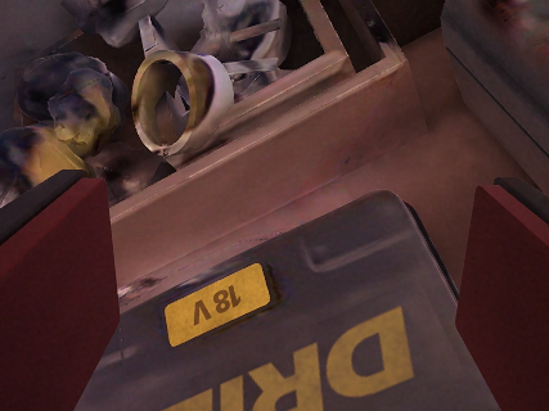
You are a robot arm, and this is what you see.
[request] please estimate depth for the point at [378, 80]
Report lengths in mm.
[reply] Looks like 432 millimetres.
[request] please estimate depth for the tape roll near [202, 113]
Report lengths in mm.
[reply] Looks like 444 millimetres.
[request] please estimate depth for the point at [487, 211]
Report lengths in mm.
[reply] Looks like 69 millimetres.
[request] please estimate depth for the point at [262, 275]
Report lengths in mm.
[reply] Looks like 388 millimetres.
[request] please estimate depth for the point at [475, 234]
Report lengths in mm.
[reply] Looks like 73 millimetres.
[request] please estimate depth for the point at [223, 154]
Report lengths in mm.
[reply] Looks like 459 millimetres.
